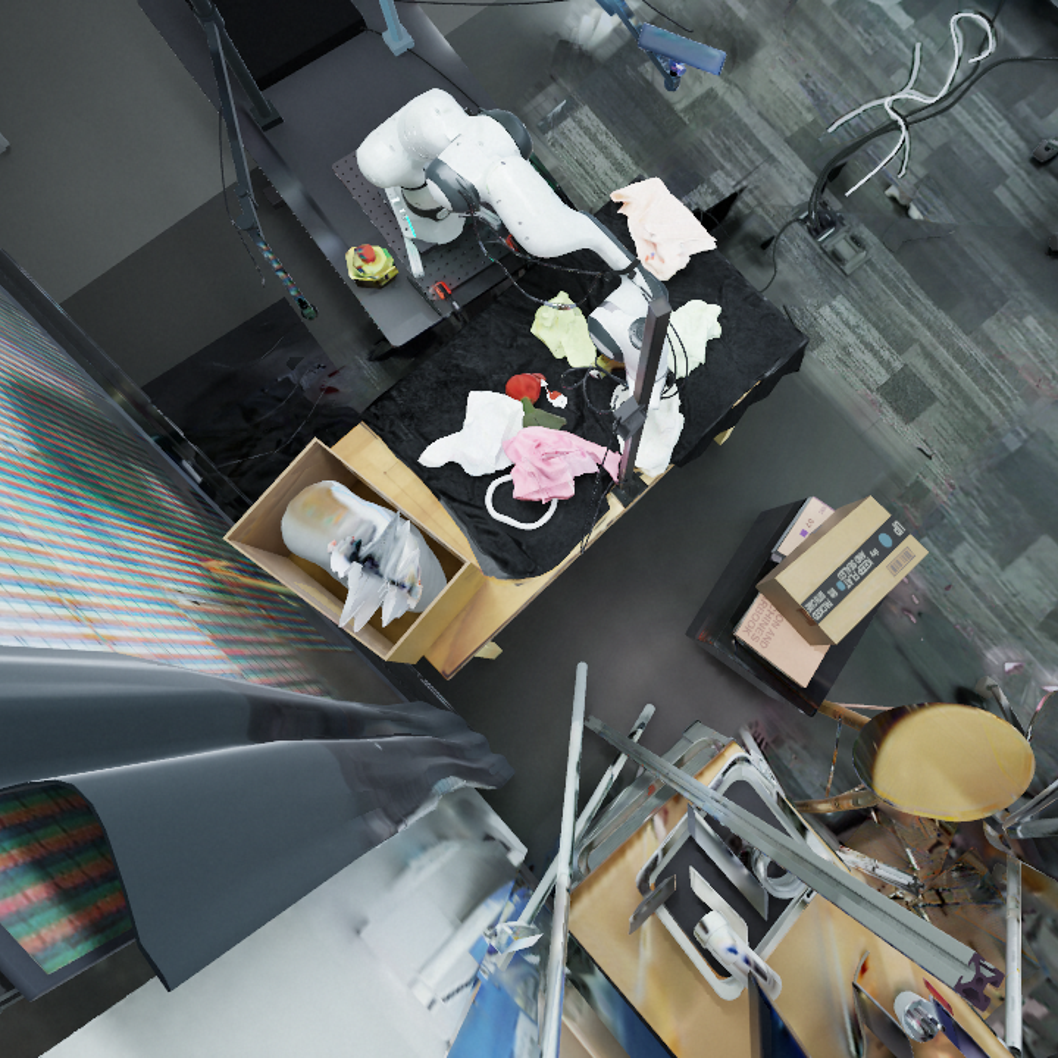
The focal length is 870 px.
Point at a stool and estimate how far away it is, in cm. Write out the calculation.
Position in the image: (939, 764)
Opposite edges: (912, 813), (919, 703)
Apparent size = sqrt((919 - 912)^2 + (813 - 703)^2) = 110 px
Actual size: about 26.5 cm
Distance from the camera = focal length * actual size / apparent size = 870 * 26.5 / 110 = 209.6 cm
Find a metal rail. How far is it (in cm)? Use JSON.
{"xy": [933, 942], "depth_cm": 82.9}
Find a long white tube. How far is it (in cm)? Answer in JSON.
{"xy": [567, 830], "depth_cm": 202.7}
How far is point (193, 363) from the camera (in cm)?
294.3
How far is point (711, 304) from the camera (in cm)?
213.6
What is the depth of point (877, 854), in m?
2.844
